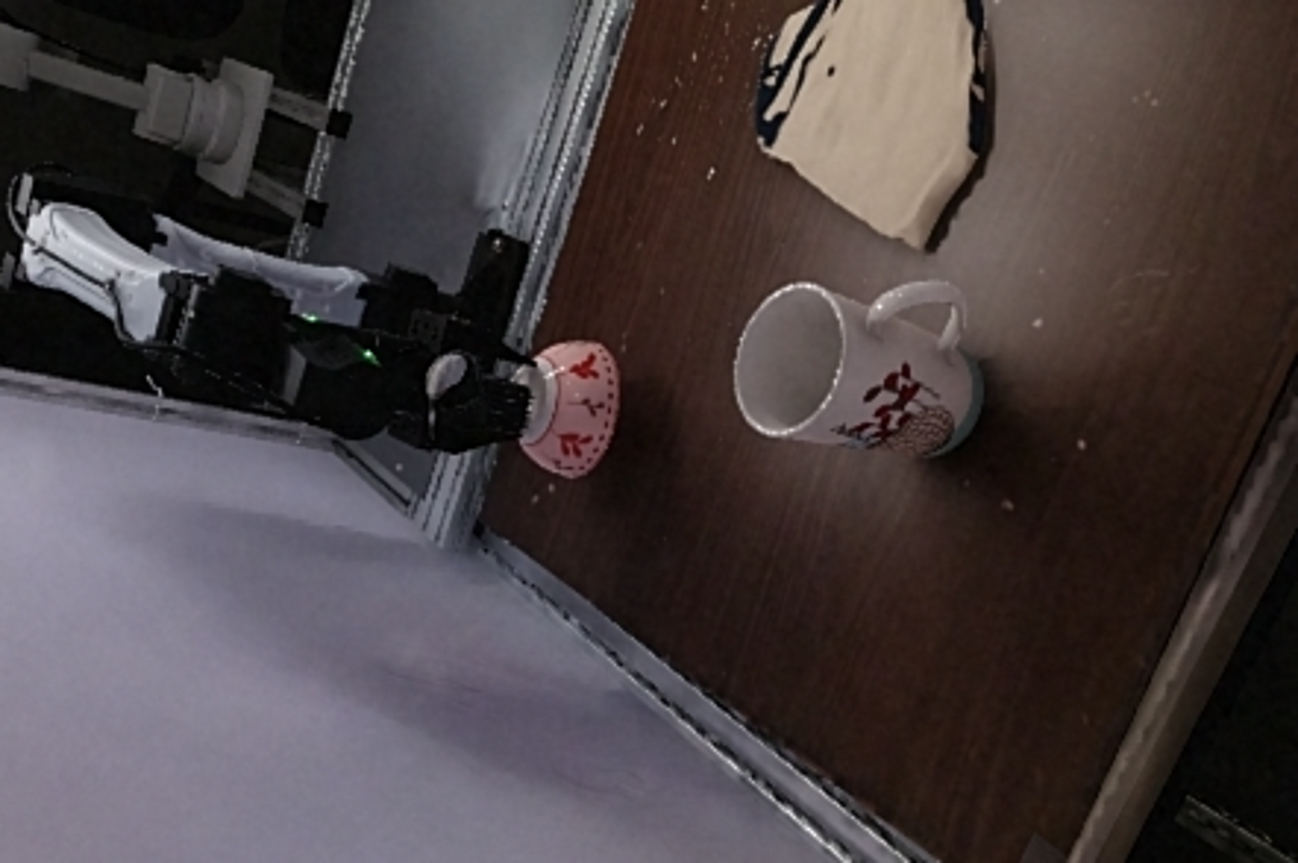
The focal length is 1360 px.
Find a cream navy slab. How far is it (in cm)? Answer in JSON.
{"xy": [885, 71], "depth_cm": 93.3}
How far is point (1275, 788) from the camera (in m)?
1.422
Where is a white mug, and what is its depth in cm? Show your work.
Pixel: (935, 391)
Endpoints: (734, 369), (980, 369)
Apparent size = 980 - 734 = 246 px
Real size ~ 15.5 cm
Depth = focal length * real size / apparent size = 1360 * 15.5 / 246 = 85.7 cm
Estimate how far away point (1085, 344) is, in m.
0.798
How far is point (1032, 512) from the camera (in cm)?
81.5
